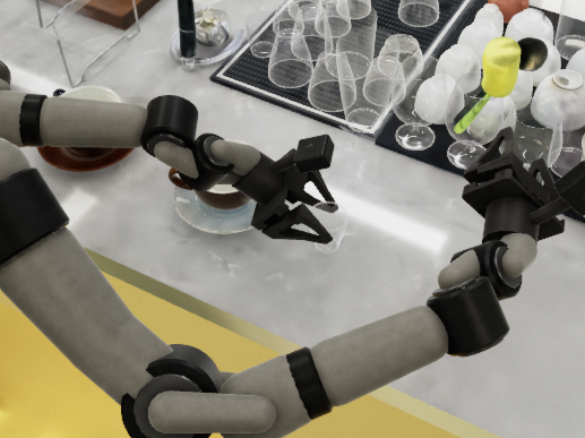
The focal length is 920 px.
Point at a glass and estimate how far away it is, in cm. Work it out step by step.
Position in the image: (299, 62)
Opposite edges: (290, 28), (290, 88)
Apparent span = 88 - 28 = 60 px
Real span: about 9.6 cm
Distance = focal length * real span / apparent span = 920 * 9.6 / 60 = 147.2 cm
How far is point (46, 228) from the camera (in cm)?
80.8
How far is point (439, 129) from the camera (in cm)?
141.3
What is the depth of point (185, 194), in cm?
130.2
